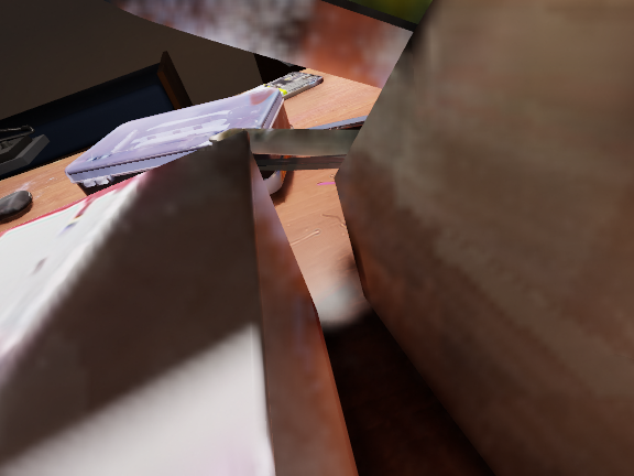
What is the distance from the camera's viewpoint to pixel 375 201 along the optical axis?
2.99 inches

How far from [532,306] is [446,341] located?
1.32 inches

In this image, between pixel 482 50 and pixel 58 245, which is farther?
pixel 58 245

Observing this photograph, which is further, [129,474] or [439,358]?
[439,358]

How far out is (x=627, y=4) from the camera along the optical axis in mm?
23

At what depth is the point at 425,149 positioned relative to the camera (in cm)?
4.8

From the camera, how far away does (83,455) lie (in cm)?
2.6

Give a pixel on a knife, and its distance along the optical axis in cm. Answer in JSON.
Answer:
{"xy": [19, 198], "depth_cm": 29.0}

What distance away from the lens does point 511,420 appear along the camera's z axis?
0.065 metres

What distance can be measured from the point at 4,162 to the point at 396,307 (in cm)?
56.5

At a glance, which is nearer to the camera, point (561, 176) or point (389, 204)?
point (561, 176)

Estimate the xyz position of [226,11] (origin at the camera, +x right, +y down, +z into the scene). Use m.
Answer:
(-0.017, -0.043, 0.059)

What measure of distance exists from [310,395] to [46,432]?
0.130ft

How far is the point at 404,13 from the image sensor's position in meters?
0.098

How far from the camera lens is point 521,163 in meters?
0.036

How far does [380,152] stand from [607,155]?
0.122 ft

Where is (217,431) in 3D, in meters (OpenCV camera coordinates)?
(-0.008, 0.015, 0.025)

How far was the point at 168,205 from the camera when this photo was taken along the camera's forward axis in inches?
2.43
